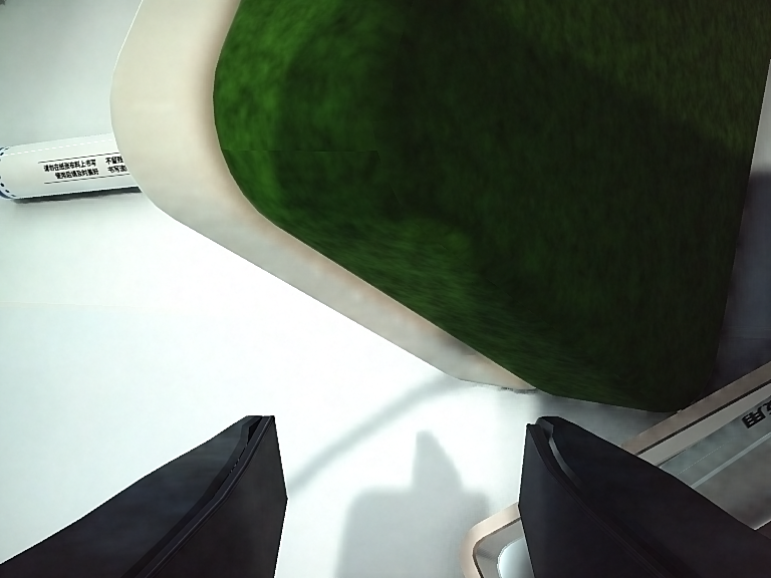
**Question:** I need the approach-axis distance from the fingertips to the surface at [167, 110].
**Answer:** Approx. 0.019 metres

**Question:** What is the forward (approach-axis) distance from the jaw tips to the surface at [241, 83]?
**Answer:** Approx. 0.014 metres

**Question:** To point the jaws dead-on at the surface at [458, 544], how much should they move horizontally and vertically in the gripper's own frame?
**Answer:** Right 0.012 metres, then down 0.046 metres

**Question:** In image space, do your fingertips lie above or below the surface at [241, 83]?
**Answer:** Below

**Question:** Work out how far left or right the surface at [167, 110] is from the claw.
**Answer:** Left 0.028 metres

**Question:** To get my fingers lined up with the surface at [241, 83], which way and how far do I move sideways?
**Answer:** Left 0.018 metres

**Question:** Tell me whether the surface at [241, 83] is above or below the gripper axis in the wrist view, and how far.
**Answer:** Up 0.042 metres

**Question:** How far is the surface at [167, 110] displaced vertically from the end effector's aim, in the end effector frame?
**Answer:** Up 0.039 metres

